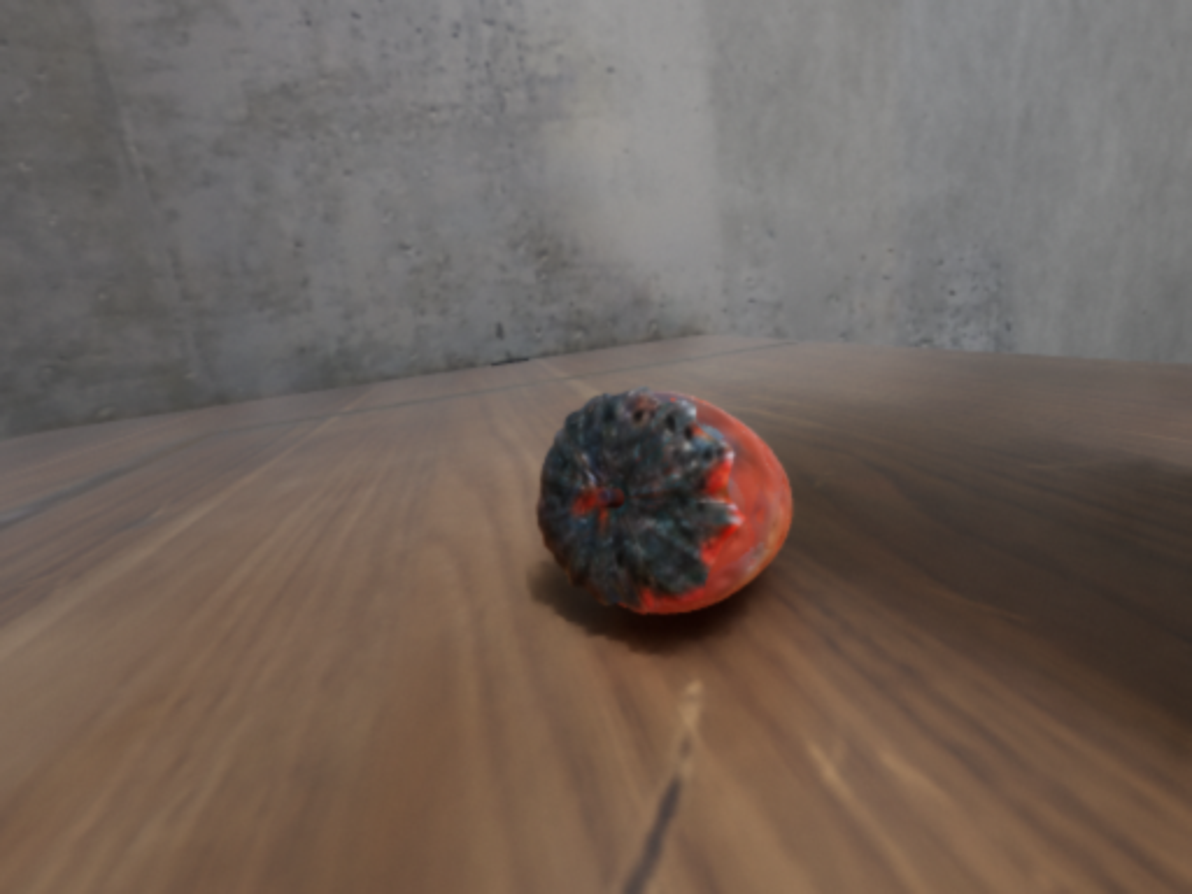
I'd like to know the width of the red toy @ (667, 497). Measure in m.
0.042
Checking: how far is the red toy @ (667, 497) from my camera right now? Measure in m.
0.076
